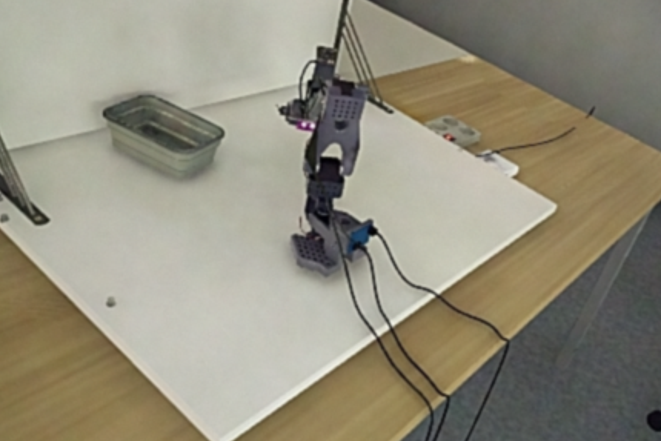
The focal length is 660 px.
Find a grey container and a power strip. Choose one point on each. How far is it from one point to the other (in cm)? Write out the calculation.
Grey container: at (189, 137), depth ~ 110.8 cm
Power strip: at (465, 132), depth ~ 148.5 cm
Offset in the image plane ~ 48.3 cm
Depth offset = 148.5 - 110.8 = 37.7 cm
Straight-line distance = sqrt(offset in the image plane**2 + depth offset**2) = sqrt(48.3**2 + 37.7**2) = 61.3 cm
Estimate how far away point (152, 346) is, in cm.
76.3
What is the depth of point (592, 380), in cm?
201.9
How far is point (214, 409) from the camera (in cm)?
71.6
